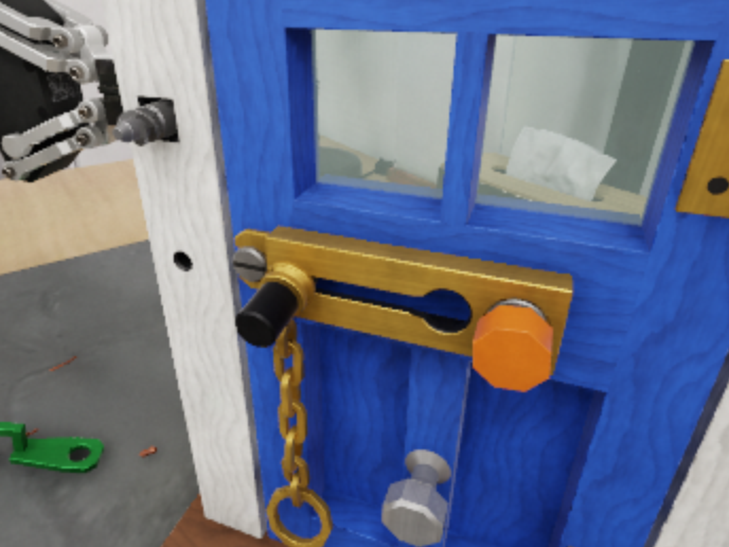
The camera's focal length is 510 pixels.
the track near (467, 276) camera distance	15.1 centimetres
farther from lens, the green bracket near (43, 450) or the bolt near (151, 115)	The green bracket
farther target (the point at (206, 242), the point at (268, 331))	The point at (206, 242)
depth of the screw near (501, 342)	13.8 centimetres
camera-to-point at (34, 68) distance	21.5 centimetres
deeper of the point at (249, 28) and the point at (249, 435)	The point at (249, 435)
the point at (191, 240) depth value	19.4 centimetres
